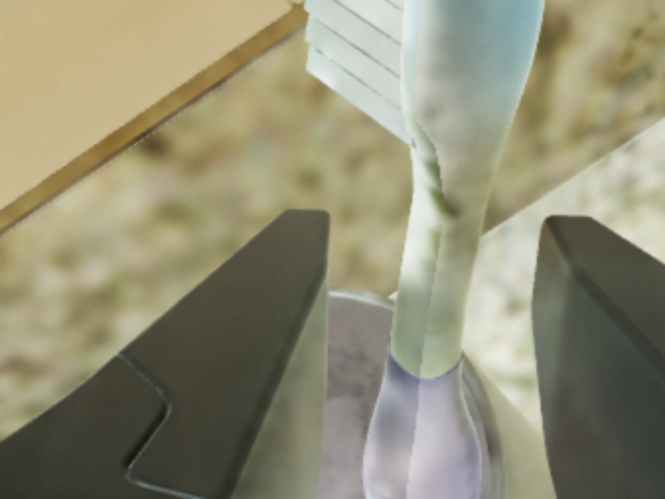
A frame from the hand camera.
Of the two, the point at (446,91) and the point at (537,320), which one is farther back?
The point at (537,320).

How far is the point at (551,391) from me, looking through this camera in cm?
10.0 centimetres.

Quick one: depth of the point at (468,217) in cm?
9.8 centimetres.

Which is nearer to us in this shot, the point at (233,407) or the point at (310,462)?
The point at (233,407).

